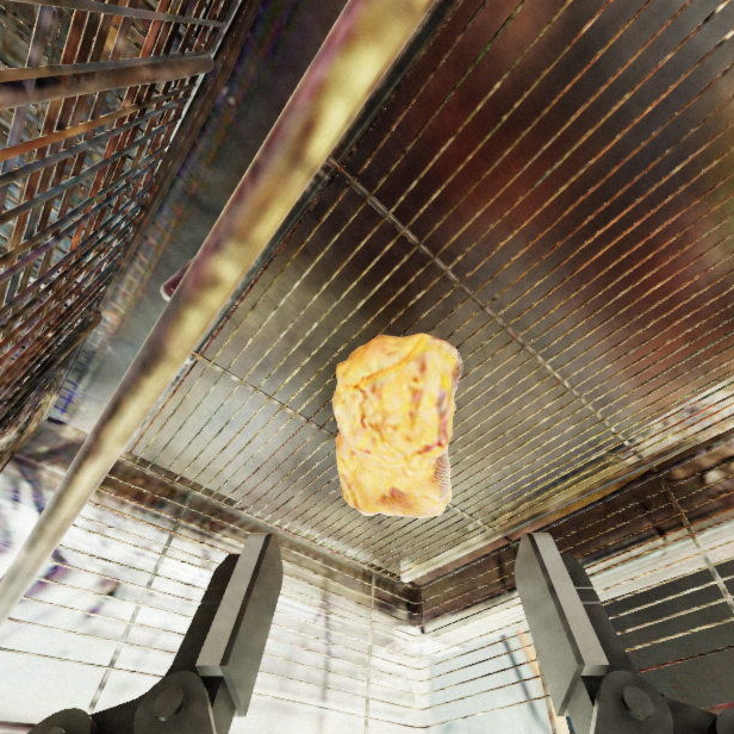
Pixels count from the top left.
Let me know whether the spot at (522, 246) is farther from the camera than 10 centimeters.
Yes
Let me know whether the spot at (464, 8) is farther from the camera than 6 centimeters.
Yes
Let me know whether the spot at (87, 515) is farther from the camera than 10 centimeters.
Yes
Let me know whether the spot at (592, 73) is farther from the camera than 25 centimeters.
No
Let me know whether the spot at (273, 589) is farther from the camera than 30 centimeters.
No
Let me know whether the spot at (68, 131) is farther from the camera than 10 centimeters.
No
